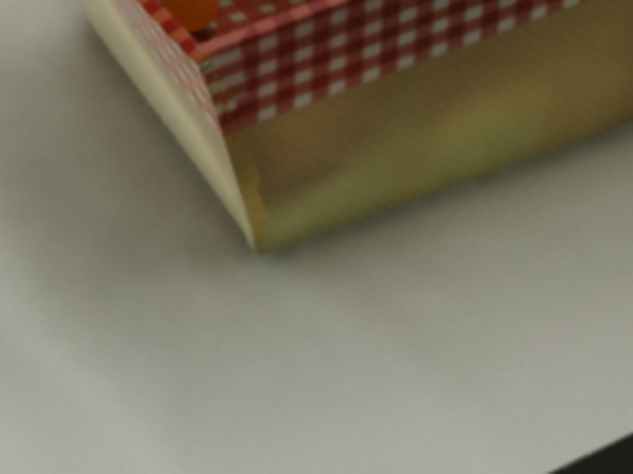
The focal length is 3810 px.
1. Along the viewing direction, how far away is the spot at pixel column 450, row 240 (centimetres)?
117.8 cm.
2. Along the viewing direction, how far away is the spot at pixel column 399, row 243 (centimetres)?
117.8 cm.
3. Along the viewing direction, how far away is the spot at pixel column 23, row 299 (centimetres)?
116.6 cm.
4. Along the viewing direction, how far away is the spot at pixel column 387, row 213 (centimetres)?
118.9 cm.
